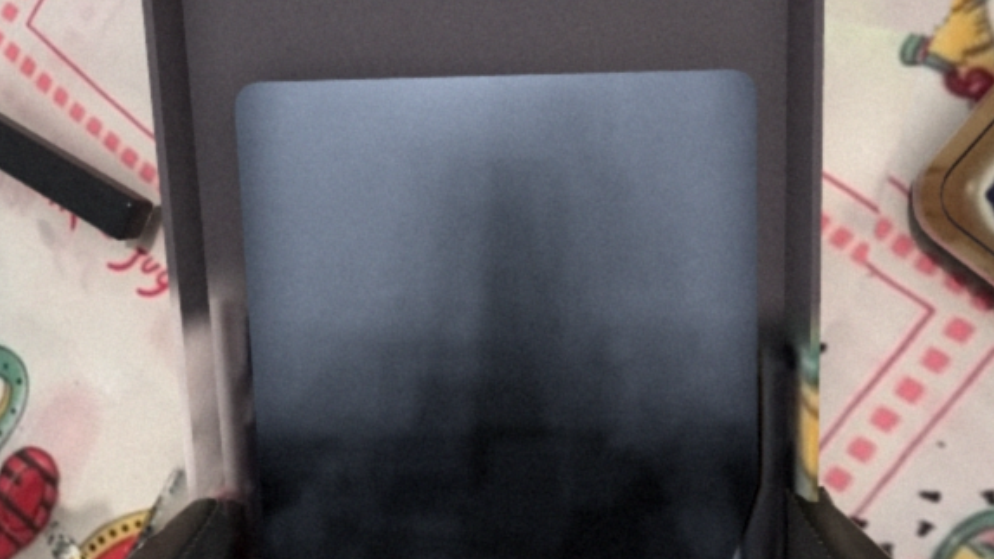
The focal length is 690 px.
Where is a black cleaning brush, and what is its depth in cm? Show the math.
Pixel: (44, 179)
Endpoints: (49, 200), (75, 156)
Size in pixels = √((75 − 49)² + (200 − 156)²) = 51 px
Real size ≈ 1.2 cm
Depth = focal length × real size / size in pixels = 690 × 1.2 / 51 = 16.2 cm
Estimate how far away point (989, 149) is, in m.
0.131
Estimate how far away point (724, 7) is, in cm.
8.8
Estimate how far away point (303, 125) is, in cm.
8.6
